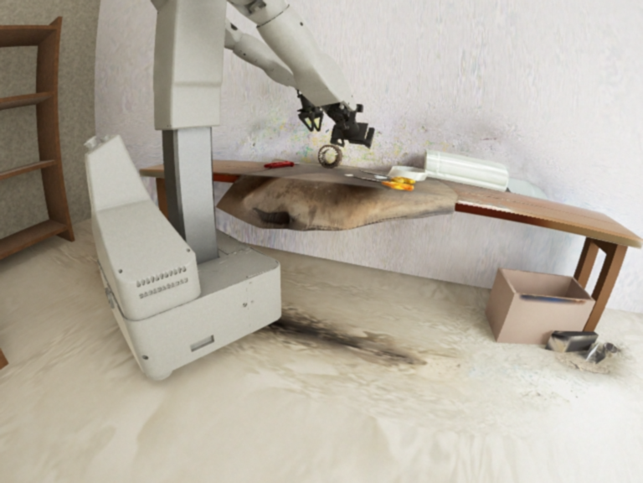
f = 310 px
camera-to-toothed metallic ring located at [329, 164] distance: 50 in
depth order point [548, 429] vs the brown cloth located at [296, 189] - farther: The brown cloth located at [296, 189]
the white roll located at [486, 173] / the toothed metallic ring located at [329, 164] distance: 25 in
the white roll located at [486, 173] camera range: 42 in
